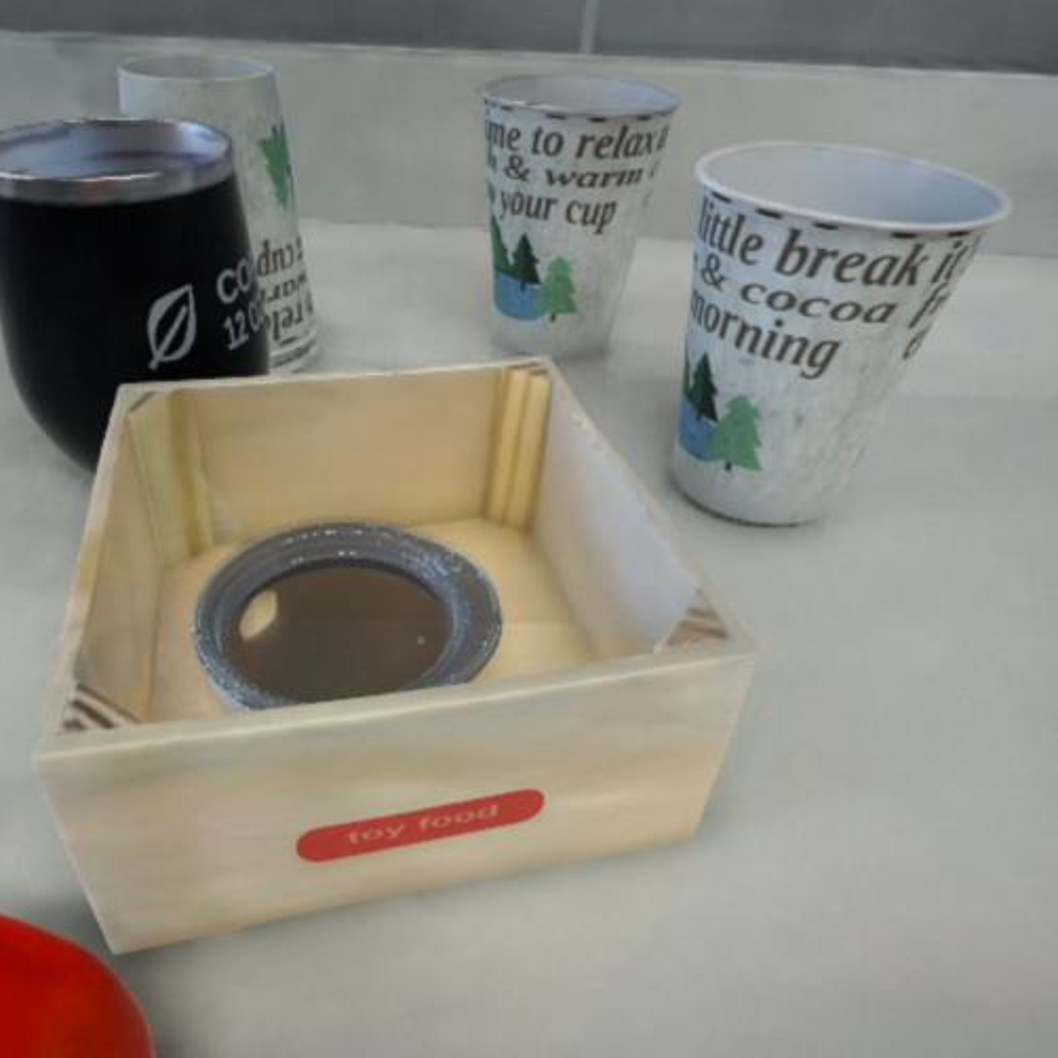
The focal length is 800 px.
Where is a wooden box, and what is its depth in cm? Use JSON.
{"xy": [492, 456], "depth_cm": 27.1}
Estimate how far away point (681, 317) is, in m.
0.445
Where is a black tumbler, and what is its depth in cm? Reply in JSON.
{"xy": [102, 294], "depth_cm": 23.6}
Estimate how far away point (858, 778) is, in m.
0.208
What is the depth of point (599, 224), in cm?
35.3
